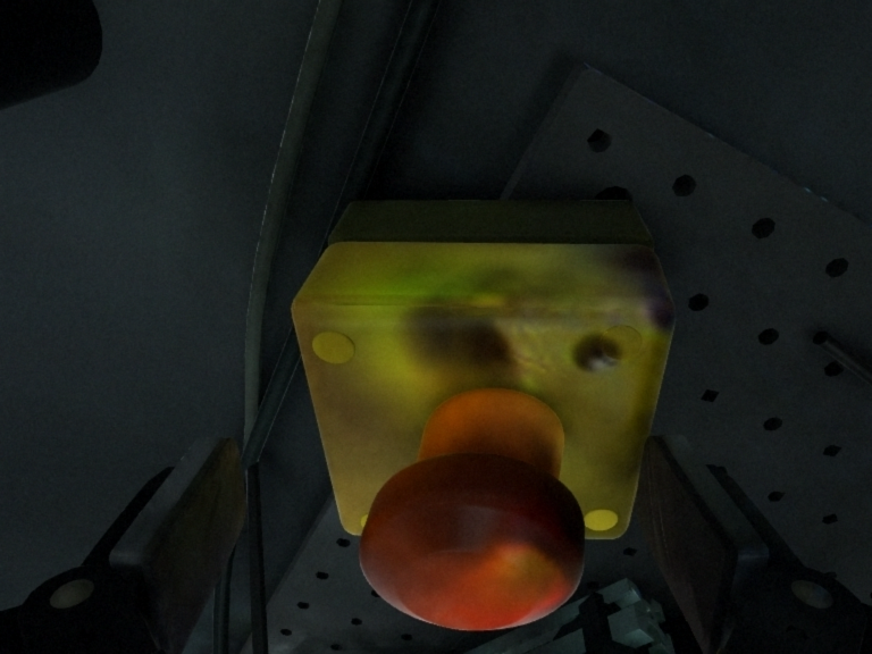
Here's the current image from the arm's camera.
How far should you strafe to line up with the point at x=510, y=18? Reply in plain English.
Centering the tool tip on the point at x=510, y=18 calls for a sideways translation of 17 mm to the right.
How far laterally do the gripper fingers have to travel to be aligned with the point at x=18, y=590? Reply in plain English.
With respect to the gripper tips, the lateral displacement of the point at x=18, y=590 is 201 mm to the left.
Report the distance the point at x=510, y=18 lies ahead of the fingertips along the gripper's heading. Reply in plain English.
The approach-axis offset between the TCP and the point at x=510, y=18 is 34 mm.
distance from fingertips to the point at x=610, y=98? Reply in plain English.
Straight-line range from the fingertips to the point at x=610, y=98: 90 mm.
What's the camera depth reading for the point at x=18, y=590? Reply in plain English.
From where the picture was taken, the point at x=18, y=590 is about 276 mm away.
